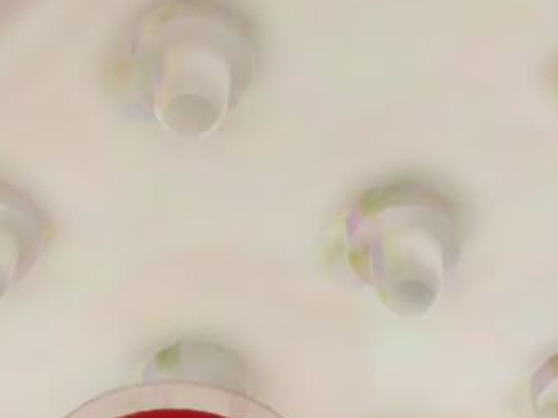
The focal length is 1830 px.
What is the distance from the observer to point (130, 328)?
0.150 meters

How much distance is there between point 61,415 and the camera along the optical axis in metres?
0.155

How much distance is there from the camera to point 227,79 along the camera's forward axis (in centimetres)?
13.0

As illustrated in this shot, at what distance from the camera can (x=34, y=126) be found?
138 millimetres

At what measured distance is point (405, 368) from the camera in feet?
0.502

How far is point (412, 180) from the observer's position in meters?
0.142

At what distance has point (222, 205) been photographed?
0.468ft

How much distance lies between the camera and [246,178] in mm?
141
